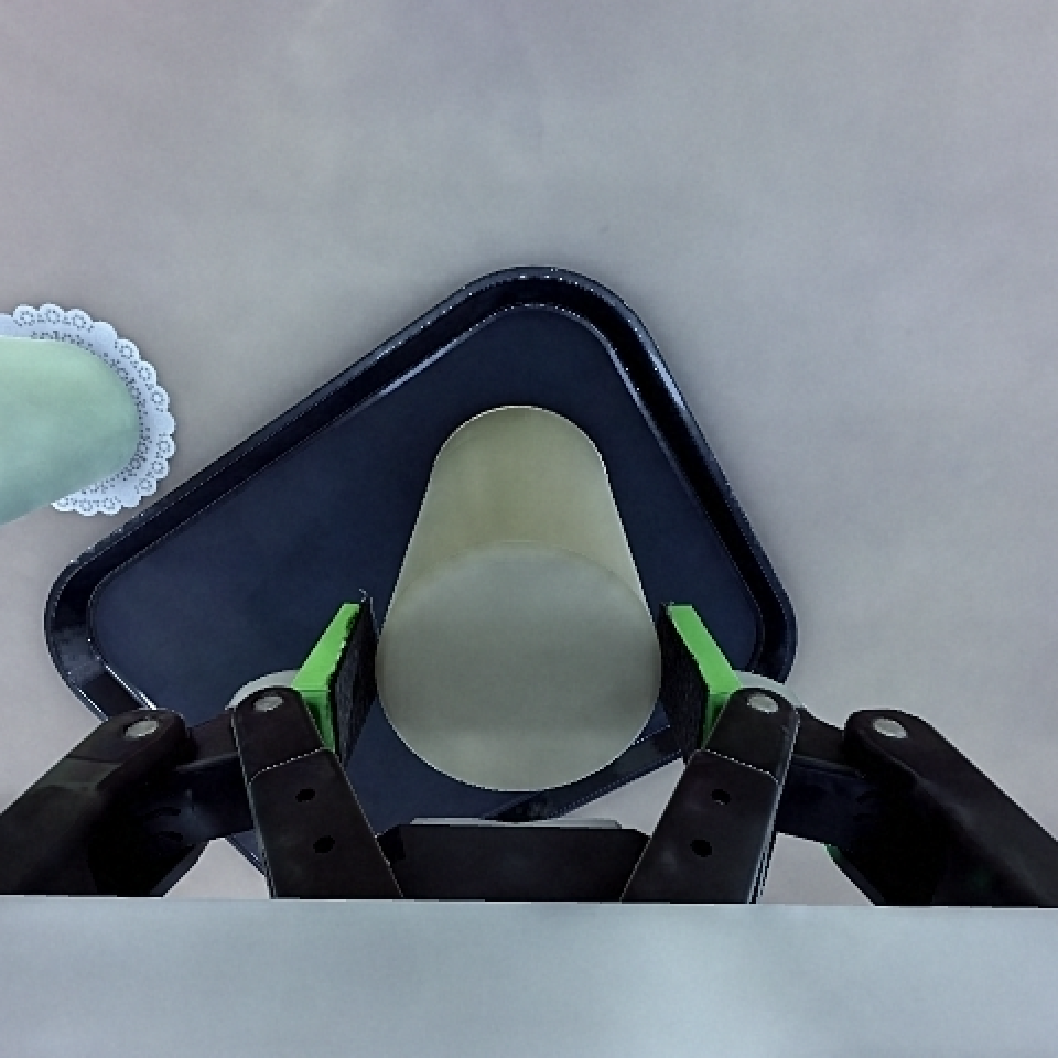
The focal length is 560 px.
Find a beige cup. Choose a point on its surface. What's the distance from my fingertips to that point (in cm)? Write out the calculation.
Where the fingertips would meet: at (516, 629), depth ≈ 15.2 cm
Beige cup: at (468, 666), depth ≈ 12.5 cm
Ahead = object depth − fingertip depth = 12.5 − 15.2 = -2.7 cm
Right of the fingertips ≈ -1.1 cm
Down from the fingertips ≈ 0.4 cm
Straight-line distance = √(ahead² + right² + down²) = √((-2.7)² + (-1.1)² + 0.4²) = 2.9 cm
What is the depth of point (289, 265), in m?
0.25
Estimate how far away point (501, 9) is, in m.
0.22
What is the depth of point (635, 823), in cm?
35.0
